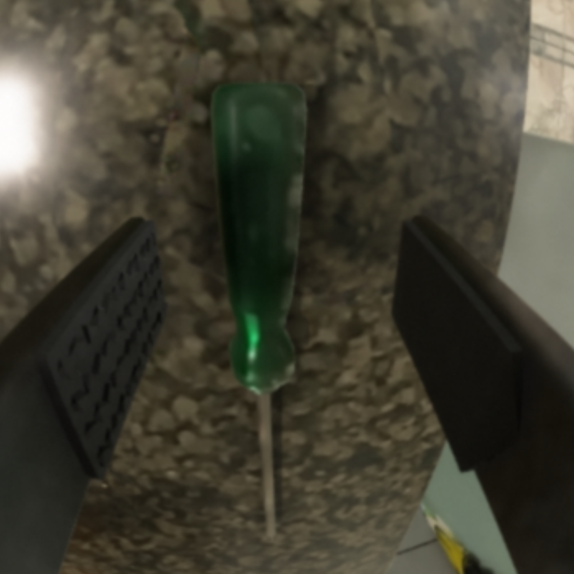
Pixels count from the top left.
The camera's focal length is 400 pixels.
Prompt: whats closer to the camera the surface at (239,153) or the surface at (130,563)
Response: the surface at (239,153)

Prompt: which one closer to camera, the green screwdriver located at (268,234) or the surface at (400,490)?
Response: the green screwdriver located at (268,234)

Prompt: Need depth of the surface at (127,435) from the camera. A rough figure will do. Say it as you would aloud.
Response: seventeen centimetres

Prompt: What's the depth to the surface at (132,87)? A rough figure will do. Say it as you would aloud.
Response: eleven centimetres

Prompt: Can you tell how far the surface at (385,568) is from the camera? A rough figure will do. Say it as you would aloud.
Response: thirty-three centimetres

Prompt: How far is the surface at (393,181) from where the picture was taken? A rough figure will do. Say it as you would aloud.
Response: fifteen centimetres

